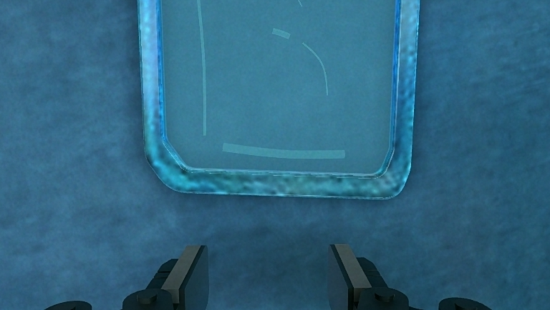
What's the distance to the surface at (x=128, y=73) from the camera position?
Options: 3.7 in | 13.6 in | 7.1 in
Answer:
7.1 in
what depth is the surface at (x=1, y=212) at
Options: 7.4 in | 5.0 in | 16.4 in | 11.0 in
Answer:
7.4 in
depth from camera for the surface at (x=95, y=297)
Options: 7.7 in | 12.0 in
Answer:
7.7 in
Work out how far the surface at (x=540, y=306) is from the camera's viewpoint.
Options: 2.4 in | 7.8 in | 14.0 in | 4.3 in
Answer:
7.8 in
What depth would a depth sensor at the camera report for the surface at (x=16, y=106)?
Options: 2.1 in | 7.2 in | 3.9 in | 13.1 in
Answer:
7.2 in
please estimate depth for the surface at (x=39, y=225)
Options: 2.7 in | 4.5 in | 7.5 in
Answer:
7.5 in
